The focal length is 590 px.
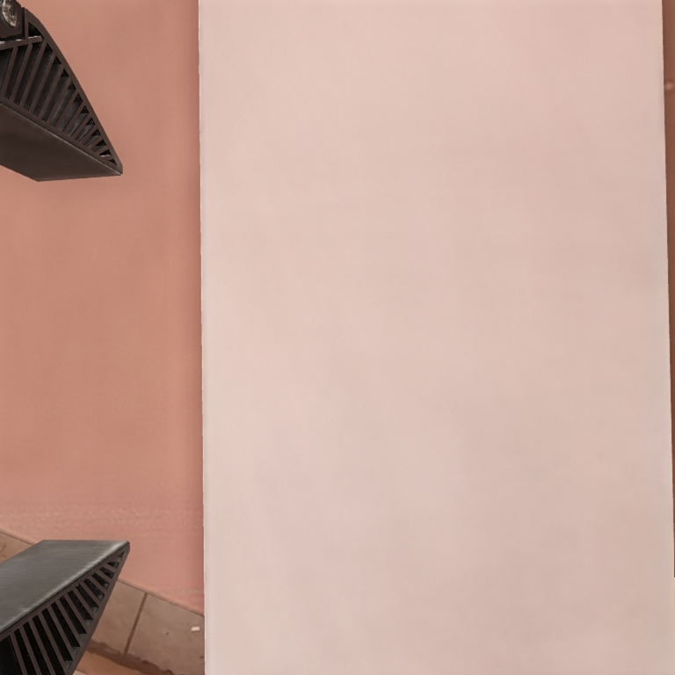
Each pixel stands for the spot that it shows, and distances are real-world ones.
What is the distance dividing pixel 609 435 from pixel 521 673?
0.259ft

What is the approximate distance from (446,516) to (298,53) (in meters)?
0.156

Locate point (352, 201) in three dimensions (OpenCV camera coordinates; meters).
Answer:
(0.005, -0.044, 0.188)

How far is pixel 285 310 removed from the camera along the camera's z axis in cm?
19.0

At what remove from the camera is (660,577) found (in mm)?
179

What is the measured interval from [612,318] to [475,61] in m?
0.092

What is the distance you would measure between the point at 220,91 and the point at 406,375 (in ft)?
0.364

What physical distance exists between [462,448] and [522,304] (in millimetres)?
49

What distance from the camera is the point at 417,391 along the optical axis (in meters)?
0.186

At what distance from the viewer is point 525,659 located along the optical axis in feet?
0.597

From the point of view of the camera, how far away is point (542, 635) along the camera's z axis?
182 millimetres

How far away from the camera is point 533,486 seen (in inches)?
7.19

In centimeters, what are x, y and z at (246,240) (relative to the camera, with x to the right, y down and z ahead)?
(-3.0, -3.2, 19.1)

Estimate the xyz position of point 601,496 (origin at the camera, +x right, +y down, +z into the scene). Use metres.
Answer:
(0.082, 0.049, 0.181)

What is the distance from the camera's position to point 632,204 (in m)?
0.181

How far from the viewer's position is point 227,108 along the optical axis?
192 millimetres

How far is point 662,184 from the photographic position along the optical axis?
181 mm

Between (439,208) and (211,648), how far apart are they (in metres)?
0.160
